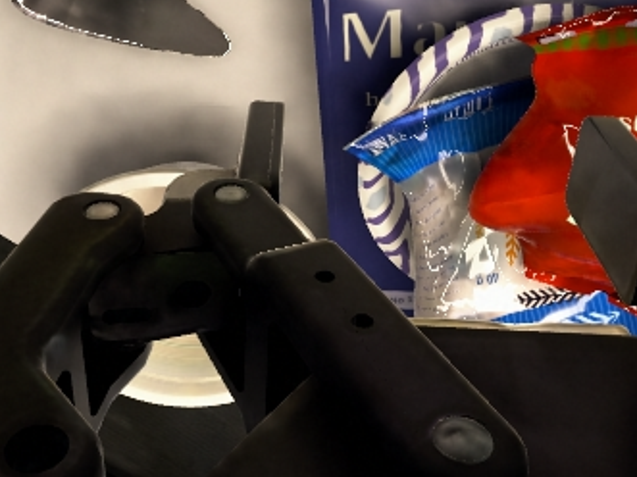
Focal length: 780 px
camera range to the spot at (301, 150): 42.8 cm
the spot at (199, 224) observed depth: 11.5 cm
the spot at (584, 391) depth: 8.9 cm
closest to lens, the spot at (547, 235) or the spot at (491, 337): the spot at (491, 337)
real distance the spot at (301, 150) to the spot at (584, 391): 34.7 cm
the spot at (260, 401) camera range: 10.5 cm
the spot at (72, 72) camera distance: 39.7 cm
